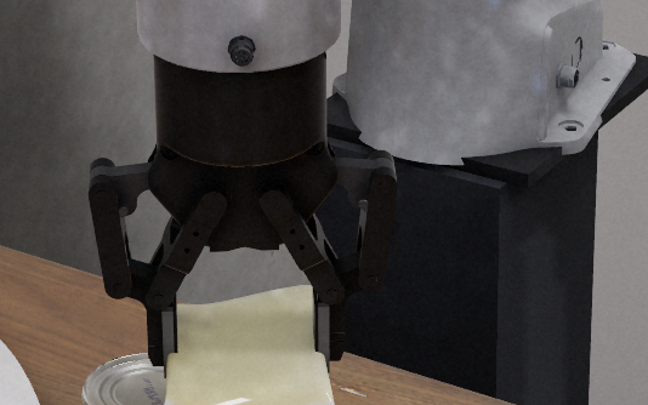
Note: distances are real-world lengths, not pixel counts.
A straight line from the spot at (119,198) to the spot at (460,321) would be 0.64 meters long.
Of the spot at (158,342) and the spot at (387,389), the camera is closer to the spot at (158,342).
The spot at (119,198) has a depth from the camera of 1.24 meters.
